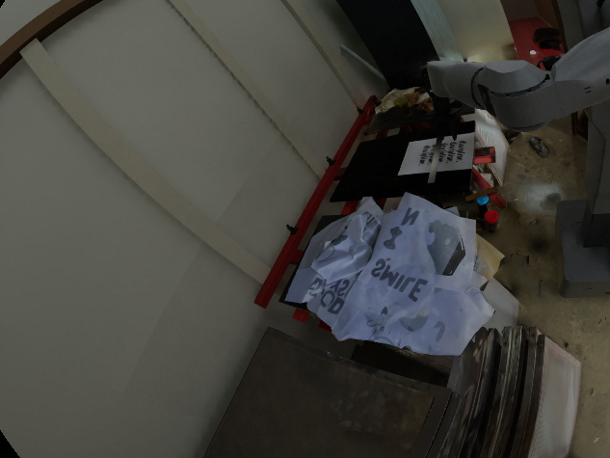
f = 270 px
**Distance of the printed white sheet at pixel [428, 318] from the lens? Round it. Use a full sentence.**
Judging by eye, the printed white sheet at pixel [428, 318] is 58 cm from the camera.

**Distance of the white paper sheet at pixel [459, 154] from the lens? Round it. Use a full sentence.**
Judging by eye, the white paper sheet at pixel [459, 154] is 84 cm from the camera.

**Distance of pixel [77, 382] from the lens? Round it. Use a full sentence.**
Judging by eye, pixel [77, 382] is 58 cm from the camera.

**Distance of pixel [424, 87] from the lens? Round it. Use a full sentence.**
Judging by eye, pixel [424, 87] is 130 cm from the camera.

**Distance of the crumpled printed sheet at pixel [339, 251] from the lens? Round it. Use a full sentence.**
Judging by eye, the crumpled printed sheet at pixel [339, 251] is 86 cm from the camera.

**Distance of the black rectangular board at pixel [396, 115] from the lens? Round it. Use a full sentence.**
Judging by eye, the black rectangular board at pixel [396, 115] is 128 cm from the camera.

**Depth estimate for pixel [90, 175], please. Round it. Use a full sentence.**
From where the picture was taken, pixel [90, 175] is about 66 cm away.

